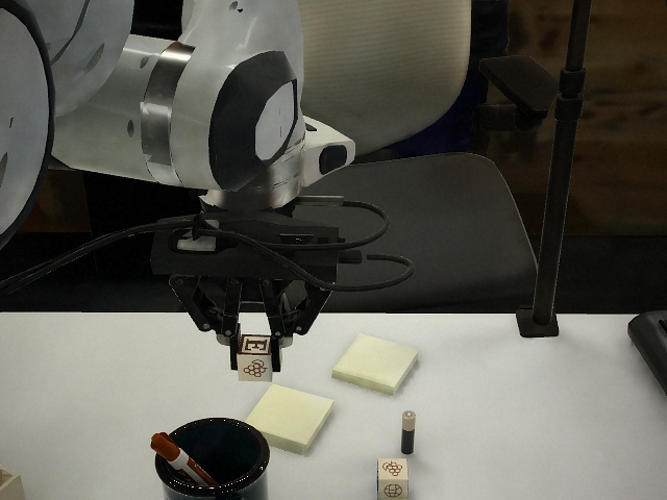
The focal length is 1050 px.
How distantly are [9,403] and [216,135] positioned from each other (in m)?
0.637

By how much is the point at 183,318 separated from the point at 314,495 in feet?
1.122

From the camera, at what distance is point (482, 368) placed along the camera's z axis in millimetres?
1221

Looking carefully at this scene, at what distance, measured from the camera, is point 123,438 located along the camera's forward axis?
1.119 meters

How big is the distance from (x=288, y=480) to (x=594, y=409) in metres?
0.351

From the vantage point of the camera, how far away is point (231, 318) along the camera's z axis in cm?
87.8

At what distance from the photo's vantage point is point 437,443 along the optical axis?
3.655ft

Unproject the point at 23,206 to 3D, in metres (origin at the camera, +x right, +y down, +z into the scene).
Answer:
(-0.095, -0.013, 0.323)

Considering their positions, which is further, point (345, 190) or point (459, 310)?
point (459, 310)

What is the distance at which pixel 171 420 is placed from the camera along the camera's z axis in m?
1.143

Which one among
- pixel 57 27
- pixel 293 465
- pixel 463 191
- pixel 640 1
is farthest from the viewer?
pixel 640 1

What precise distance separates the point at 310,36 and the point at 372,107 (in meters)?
0.188

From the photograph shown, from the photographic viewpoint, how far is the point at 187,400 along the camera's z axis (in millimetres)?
1171

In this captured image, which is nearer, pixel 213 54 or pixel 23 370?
pixel 213 54

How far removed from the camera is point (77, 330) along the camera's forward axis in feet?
4.199

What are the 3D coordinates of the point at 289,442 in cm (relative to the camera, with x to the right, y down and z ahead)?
(-4.6, 20.1, 110.1)

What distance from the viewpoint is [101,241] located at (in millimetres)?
730
